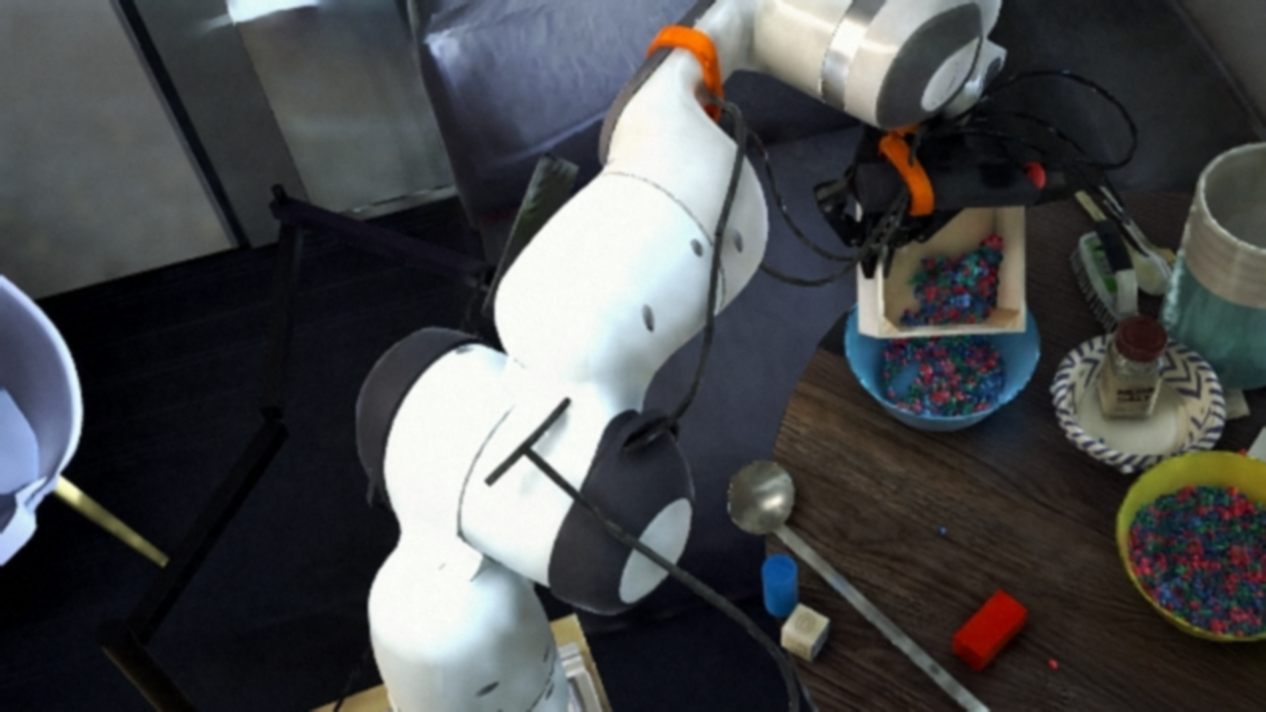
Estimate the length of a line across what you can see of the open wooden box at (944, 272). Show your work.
Real size ≈ 14.4 cm
Edges: (857, 276), (1024, 269)
Apparent size = √((1024 − 857)² + (276 − 269)²) = 167 px
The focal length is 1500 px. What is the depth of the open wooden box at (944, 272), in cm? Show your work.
Distance from the camera = focal length × real size / apparent size = 1500 × 14.4 / 167 = 129.3 cm
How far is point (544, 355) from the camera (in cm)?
83.4
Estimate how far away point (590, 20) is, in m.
2.328
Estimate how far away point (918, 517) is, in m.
1.348
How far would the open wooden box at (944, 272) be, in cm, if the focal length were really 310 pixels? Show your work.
Distance from the camera = focal length × real size / apparent size = 310 × 14.4 / 167 = 26.7 cm
